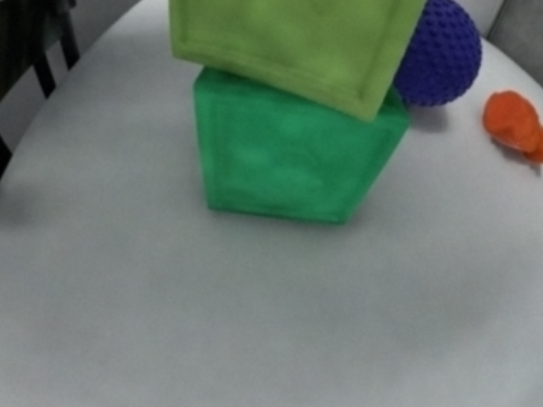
Question: need distance the orange animal toy located at (x=506, y=110) to the green block located at (x=324, y=171)
Use cm.
Answer: They're about 20.4 centimetres apart.

Question: From the surface at (x=238, y=304), how far is the surface at (x=16, y=93) (cm)?
Answer: Best guess: 122.9 centimetres.

Question: Give the 3D distance separating the surface at (x=180, y=101) and the surface at (x=258, y=256). Use cm.
Answer: 9.8 centimetres or so.

Question: Work out how far the orange animal toy located at (x=506, y=110) is from the camera's viewpoint. Use cm.
Answer: It's about 14.3 centimetres away.

Question: How far away does the green block located at (x=324, y=171) sit from the point where this was shot (cm)?
Answer: I'd estimate 7.5 centimetres.

Question: depth from camera for the surface at (x=273, y=215)
Use cm.
Answer: 9.5 centimetres from the camera.

